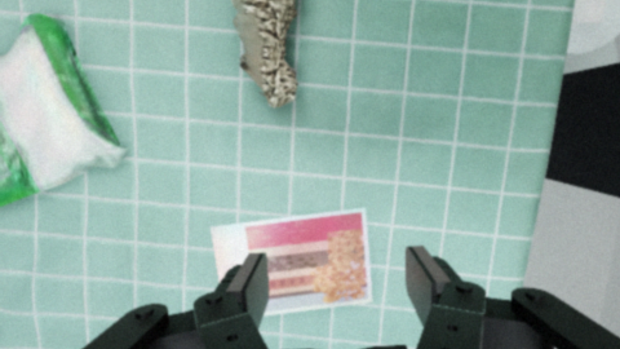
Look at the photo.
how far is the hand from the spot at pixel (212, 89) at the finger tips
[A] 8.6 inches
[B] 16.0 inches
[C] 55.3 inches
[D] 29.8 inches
[A]
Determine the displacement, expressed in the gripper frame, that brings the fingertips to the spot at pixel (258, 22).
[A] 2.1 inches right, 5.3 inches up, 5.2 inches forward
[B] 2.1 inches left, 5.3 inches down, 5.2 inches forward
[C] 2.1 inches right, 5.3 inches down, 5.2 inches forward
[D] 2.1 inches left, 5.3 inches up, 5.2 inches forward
[D]
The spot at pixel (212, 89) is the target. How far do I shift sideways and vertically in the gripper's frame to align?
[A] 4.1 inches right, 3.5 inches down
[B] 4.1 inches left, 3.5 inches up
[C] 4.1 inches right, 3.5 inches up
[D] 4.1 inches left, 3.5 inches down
[B]
